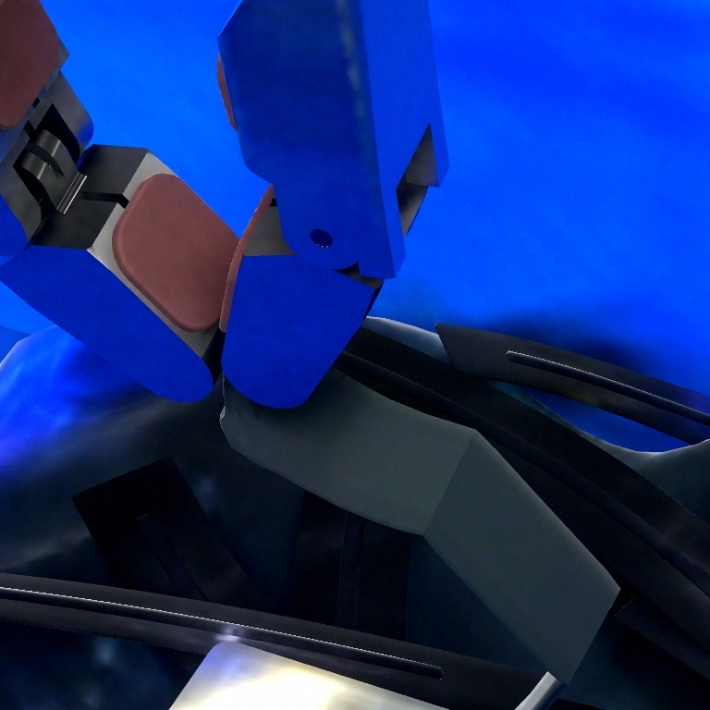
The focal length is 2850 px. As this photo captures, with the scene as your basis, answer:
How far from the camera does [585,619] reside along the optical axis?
25.24 inches

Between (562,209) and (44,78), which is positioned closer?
(44,78)

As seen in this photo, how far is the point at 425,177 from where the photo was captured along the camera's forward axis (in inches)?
23.34

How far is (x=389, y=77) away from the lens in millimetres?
551

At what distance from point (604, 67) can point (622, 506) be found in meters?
0.140

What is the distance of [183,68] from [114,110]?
0.116 ft

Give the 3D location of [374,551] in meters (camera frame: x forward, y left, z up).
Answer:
(0.775, -0.005, -0.053)

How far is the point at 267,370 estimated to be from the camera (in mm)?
614

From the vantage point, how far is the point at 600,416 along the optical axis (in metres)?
0.917

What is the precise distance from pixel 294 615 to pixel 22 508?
10.4cm

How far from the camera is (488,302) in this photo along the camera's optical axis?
0.910 metres

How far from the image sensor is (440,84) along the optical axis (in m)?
0.870

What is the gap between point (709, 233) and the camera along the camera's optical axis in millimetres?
859

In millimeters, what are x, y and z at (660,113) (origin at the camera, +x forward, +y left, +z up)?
(842, -90, 71)

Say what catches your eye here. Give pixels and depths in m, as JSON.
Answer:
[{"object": "dark strip", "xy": [534, 578], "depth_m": 0.634}]

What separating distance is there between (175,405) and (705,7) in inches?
7.61

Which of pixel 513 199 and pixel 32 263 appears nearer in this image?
pixel 32 263
